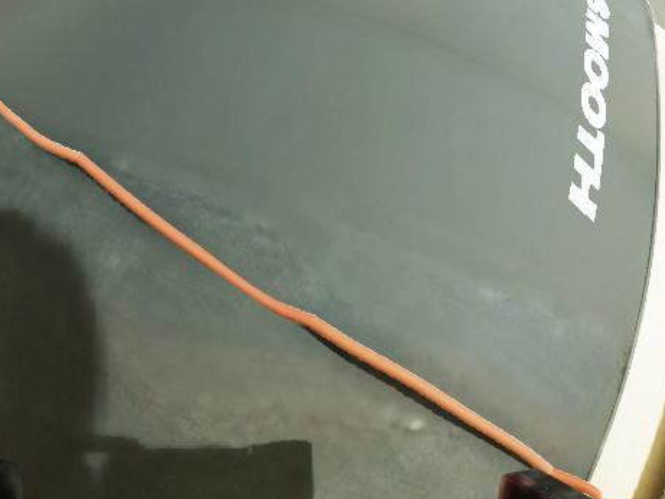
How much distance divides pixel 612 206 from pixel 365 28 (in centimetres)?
11.5

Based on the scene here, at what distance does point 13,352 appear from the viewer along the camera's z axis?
11.4cm

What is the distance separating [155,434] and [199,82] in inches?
4.66

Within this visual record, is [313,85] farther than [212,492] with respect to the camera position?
Yes

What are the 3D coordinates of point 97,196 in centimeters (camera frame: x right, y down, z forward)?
(-7.8, -1.9, 12.7)

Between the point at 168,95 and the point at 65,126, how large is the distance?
0.136ft

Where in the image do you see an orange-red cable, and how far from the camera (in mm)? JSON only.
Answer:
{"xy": [468, 416], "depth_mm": 114}

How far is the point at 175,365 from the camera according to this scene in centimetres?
11.8

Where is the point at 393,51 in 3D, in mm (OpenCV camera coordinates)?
(23, -73, 145)

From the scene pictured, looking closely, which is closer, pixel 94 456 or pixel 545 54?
pixel 94 456

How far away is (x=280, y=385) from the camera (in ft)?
0.390

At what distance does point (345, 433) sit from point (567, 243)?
9.8cm

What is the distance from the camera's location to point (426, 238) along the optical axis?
131 millimetres

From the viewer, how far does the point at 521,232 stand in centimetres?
13.4

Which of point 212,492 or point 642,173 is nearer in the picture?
point 212,492

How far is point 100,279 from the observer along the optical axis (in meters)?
0.121

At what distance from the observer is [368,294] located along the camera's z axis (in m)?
0.126

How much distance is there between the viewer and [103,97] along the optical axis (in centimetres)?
13.5
